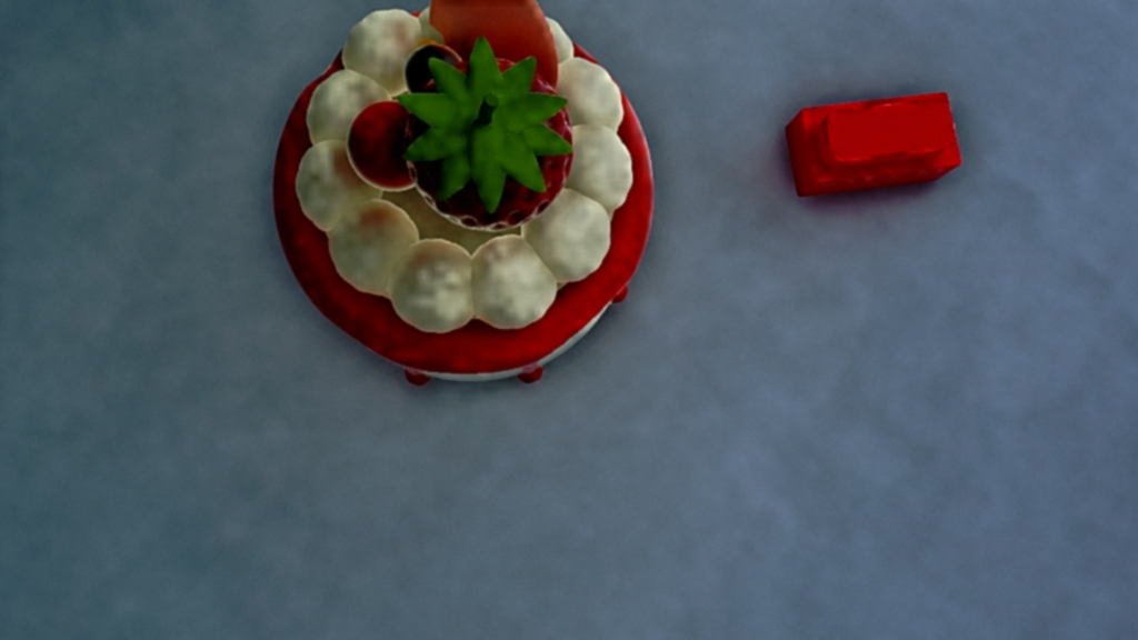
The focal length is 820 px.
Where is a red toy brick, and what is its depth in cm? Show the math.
Pixel: (861, 155)
Edge pixels: (867, 101), (878, 187)
Apparent size = sqrt((878 - 867)^2 + (187 - 101)^2) = 87 px
Real size ≈ 1.8 cm
Distance from the camera = focal length * real size / apparent size = 820 * 1.8 / 87 = 17.0 cm
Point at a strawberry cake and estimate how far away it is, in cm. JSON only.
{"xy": [487, 170], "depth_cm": 10.2}
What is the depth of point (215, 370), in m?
0.16
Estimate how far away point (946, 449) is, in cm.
16.8
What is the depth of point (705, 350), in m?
0.17
